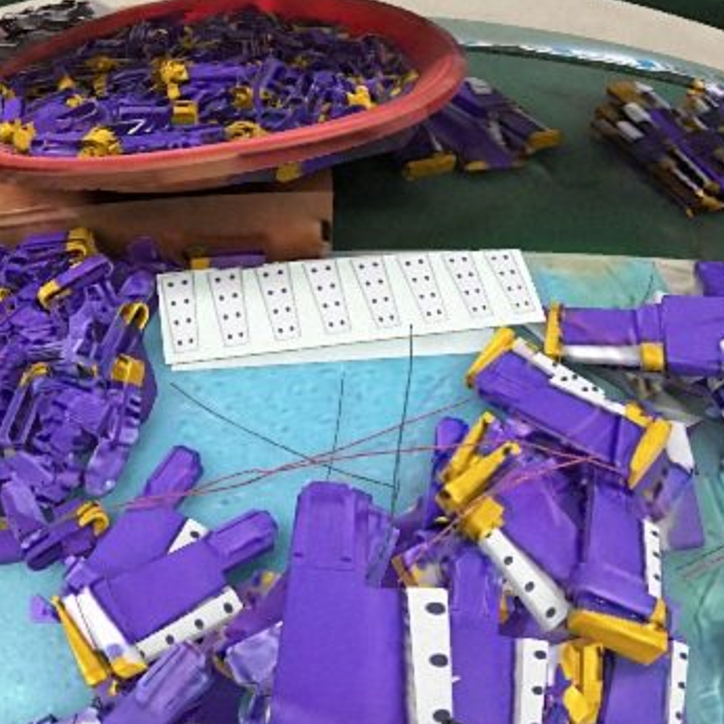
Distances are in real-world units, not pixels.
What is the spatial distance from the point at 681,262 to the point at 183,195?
1.059 feet

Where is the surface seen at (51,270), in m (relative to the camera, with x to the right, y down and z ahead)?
(-0.158, -0.047, 0.247)

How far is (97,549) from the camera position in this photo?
7.40 inches

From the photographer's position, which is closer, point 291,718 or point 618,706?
point 291,718

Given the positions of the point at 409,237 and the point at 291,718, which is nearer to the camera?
the point at 291,718

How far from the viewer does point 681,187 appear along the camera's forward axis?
1.295 feet

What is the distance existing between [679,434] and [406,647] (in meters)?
0.188

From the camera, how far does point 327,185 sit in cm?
26.1

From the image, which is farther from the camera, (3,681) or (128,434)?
(128,434)

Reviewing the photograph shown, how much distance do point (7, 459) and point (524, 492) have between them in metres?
0.208

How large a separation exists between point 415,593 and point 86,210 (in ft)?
0.791

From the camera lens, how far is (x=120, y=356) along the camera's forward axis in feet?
0.732

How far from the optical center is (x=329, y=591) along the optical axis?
0.341ft

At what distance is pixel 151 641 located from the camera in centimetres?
15.8

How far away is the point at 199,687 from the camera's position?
0.463 ft

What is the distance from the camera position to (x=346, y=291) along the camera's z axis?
10.89 inches

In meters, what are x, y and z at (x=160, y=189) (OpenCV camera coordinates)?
(-0.097, -0.084, 0.246)

